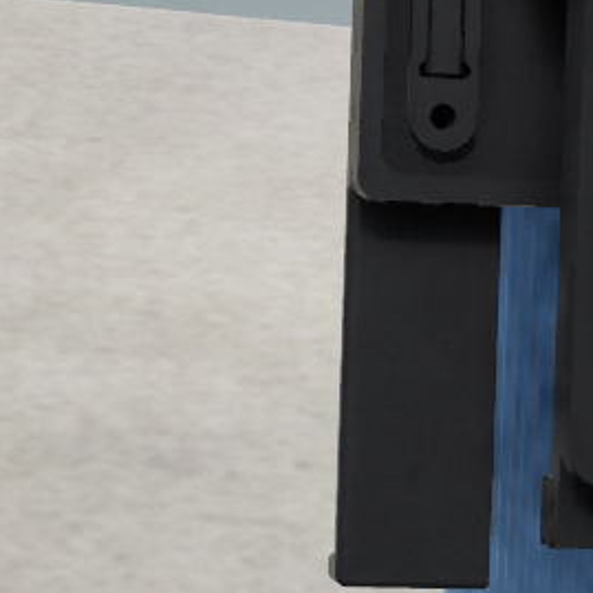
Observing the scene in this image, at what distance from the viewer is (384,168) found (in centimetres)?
38.6

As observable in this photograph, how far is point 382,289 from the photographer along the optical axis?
392mm

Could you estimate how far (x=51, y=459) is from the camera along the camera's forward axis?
57.4 centimetres

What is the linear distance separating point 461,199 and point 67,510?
0.19 meters

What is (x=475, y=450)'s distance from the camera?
0.39m

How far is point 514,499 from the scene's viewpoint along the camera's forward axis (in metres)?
0.47

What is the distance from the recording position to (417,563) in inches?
15.48

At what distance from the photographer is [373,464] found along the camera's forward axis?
0.39 metres

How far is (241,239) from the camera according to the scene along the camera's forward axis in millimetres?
685

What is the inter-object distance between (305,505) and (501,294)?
11.4 centimetres

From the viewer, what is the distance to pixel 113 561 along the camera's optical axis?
1.765 feet

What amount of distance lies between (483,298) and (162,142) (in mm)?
352

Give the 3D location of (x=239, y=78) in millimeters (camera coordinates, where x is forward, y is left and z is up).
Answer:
(789, 15, 58)

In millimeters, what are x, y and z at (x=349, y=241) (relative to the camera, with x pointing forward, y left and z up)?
(392, -7, 7)

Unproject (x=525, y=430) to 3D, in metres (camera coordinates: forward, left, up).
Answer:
(0.467, -0.036, -0.021)

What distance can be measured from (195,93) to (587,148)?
0.41 meters
